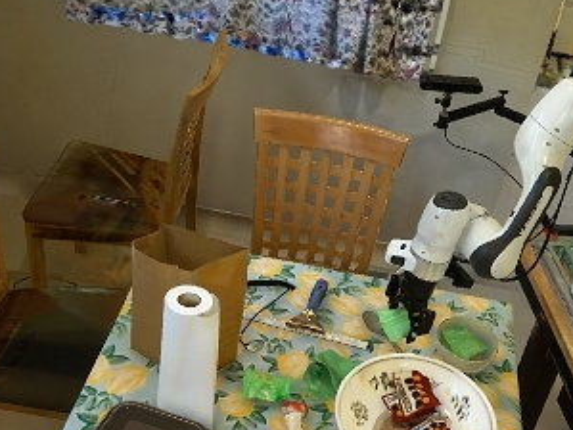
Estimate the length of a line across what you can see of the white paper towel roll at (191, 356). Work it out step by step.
True size ~ 10.8 cm
Edges: (161, 355), (218, 358)
Size in the image = sqrt((218 - 161)**2 + (358 - 355)**2) = 57 px
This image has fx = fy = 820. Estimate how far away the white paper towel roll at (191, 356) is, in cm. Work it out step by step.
Depth = focal length * true size / size in the image = 820 * 10.8 / 57 = 155.4 cm
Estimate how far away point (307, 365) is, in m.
1.785
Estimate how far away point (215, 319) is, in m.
1.468
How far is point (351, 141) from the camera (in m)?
2.266
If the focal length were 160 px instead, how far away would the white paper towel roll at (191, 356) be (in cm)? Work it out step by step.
Depth = focal length * true size / size in the image = 160 * 10.8 / 57 = 30.3 cm
